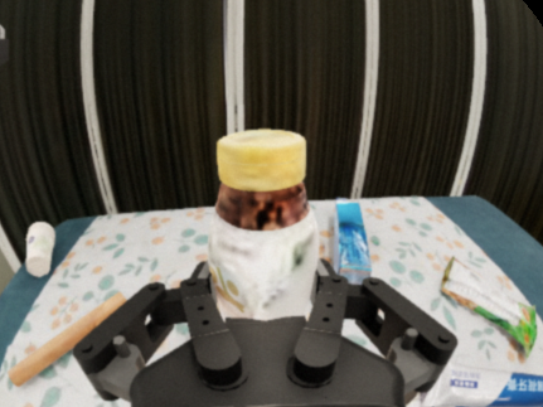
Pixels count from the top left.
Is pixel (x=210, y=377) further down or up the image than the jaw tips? Down.
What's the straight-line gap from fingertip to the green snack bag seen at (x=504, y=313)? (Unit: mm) About 384 mm.
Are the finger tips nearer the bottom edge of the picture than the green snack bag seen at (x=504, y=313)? No.
